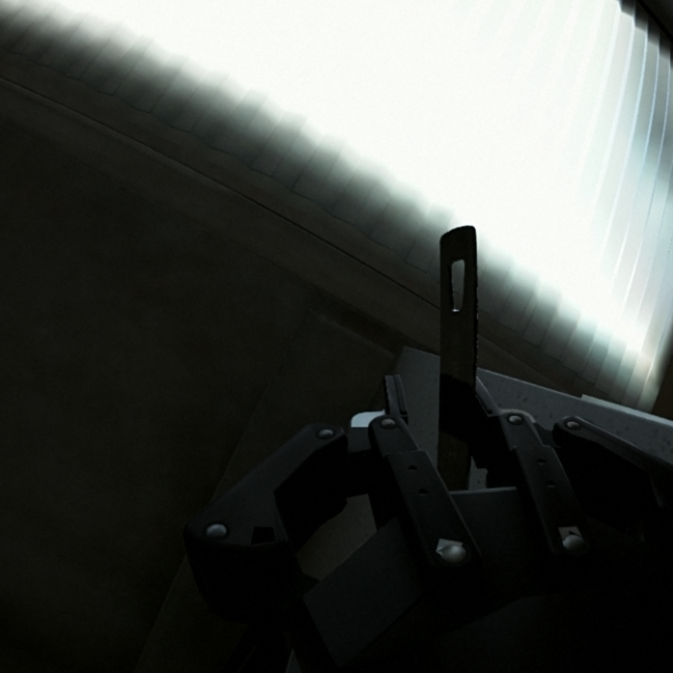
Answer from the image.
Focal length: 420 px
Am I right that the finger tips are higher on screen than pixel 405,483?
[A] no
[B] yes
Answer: B
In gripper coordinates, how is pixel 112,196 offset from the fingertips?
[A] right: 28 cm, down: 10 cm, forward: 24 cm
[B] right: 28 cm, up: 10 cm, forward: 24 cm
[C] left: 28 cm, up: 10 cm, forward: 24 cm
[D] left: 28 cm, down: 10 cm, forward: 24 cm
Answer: C
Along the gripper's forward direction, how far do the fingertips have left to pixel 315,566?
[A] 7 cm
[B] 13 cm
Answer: B
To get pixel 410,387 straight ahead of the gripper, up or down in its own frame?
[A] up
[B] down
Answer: B
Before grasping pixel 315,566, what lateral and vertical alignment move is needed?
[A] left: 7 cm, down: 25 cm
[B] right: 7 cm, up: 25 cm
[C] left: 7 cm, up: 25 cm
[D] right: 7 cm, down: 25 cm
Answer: A
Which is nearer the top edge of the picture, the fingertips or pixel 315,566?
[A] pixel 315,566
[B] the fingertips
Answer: B
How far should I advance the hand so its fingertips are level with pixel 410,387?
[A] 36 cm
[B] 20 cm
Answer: B
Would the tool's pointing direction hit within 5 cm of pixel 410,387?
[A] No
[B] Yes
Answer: A
